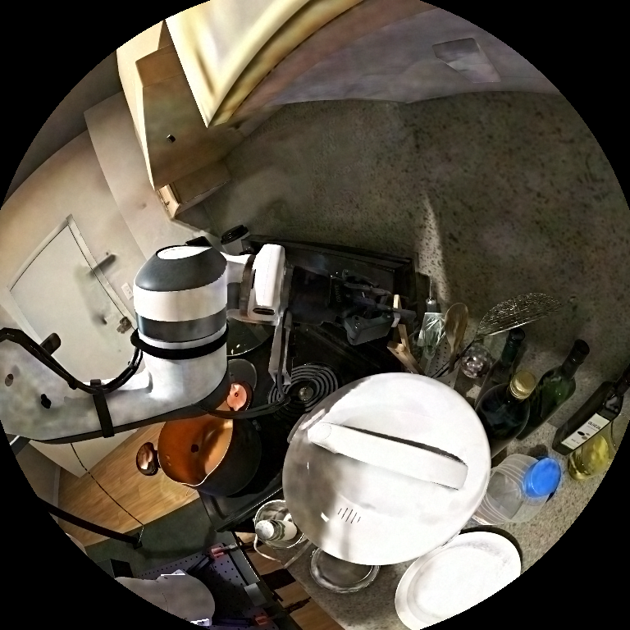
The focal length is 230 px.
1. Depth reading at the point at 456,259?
336 millimetres.
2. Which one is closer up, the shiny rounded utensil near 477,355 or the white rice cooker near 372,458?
The white rice cooker.
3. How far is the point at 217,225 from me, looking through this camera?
1444 millimetres.
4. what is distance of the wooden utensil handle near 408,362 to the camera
313 millimetres.
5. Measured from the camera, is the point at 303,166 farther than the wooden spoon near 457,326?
Yes.
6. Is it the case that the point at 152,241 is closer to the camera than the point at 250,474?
No.
